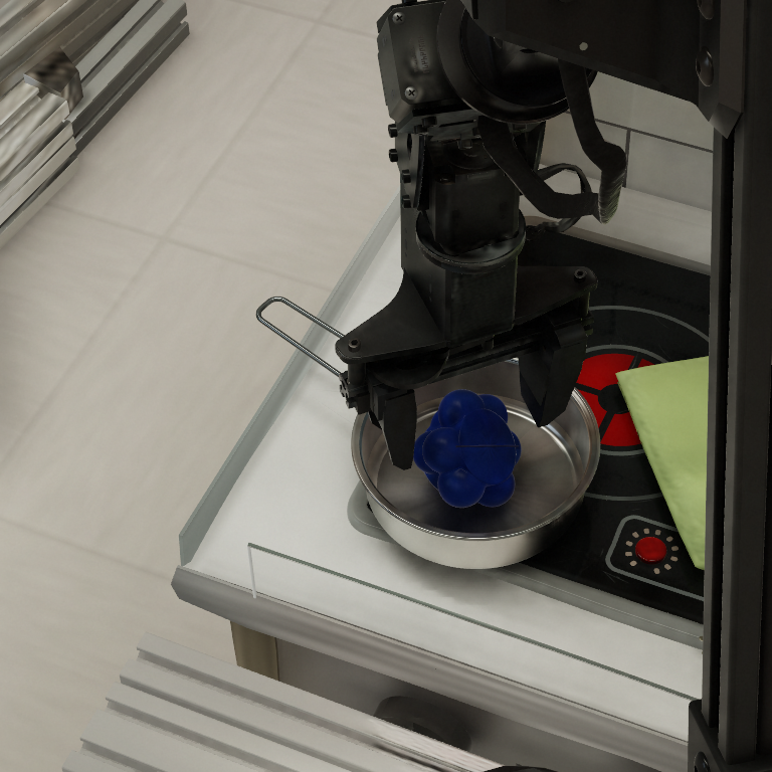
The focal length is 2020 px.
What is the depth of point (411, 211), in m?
0.723
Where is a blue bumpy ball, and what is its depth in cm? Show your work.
Pixel: (478, 465)
Opposite edges: (457, 507), (477, 395)
Apparent size = √((477 − 457)² + (507 − 395)²) = 114 px
Real size ≈ 4.6 cm
Depth = focal length × real size / apparent size = 2020 × 4.6 / 114 = 81.5 cm
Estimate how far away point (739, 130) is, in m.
0.382
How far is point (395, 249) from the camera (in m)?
0.915
